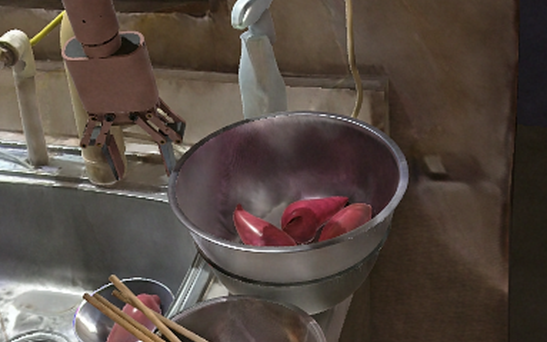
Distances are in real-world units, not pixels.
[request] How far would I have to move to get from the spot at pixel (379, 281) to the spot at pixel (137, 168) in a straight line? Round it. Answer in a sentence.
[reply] The distance is about 0.4 m.
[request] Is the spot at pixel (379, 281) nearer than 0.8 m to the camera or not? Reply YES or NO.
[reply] NO
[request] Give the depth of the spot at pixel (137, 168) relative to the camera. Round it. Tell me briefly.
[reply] Approximately 1.4 m.
